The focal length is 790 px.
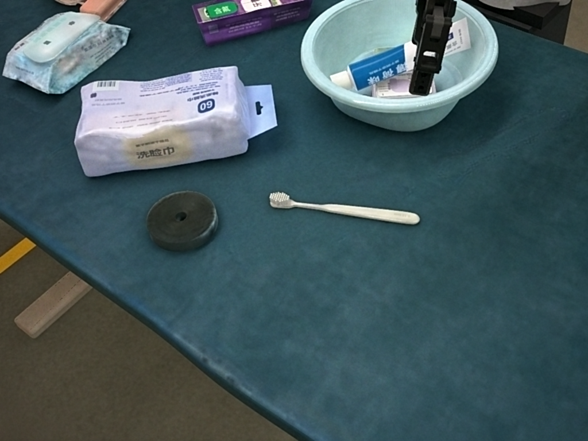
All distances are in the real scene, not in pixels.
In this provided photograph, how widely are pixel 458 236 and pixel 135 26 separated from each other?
66.6 cm

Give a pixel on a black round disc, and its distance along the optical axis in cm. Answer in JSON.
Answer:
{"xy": [183, 217], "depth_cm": 99.3}

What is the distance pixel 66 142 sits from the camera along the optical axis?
1.119 metres

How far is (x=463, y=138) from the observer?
1.048m

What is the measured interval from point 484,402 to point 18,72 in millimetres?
830

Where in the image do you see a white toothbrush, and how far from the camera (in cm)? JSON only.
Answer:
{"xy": [281, 198], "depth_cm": 98.9}

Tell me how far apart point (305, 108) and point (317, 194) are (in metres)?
0.169

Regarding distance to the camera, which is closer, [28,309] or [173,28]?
[173,28]

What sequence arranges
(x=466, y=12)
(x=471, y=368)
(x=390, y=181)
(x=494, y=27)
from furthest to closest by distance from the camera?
(x=494, y=27), (x=466, y=12), (x=390, y=181), (x=471, y=368)

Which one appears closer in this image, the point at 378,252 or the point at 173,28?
the point at 378,252

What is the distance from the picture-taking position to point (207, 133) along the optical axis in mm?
1020

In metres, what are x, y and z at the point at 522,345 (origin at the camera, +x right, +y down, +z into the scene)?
(0.242, 0.132, 0.836)

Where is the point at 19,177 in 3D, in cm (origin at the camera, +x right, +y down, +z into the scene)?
(-37.7, -5.9, 108.1)

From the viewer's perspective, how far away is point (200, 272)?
942 mm

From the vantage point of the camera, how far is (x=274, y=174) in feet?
3.406

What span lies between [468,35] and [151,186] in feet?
1.555

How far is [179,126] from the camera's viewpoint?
101.3cm

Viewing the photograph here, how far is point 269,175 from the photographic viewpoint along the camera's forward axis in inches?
40.85

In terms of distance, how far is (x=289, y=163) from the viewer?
1048 millimetres
